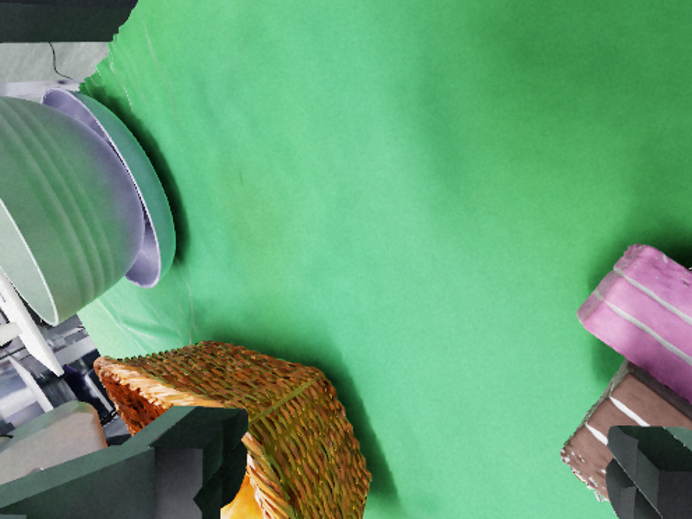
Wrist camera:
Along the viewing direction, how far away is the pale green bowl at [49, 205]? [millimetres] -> Close to 308 mm.
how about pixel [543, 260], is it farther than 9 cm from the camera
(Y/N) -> Y.
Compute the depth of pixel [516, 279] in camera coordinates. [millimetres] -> 170 mm from the camera.
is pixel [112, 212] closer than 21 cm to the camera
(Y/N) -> N.
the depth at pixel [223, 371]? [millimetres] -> 352 mm or so.
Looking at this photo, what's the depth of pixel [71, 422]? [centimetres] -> Somewhere near 36.8 cm.
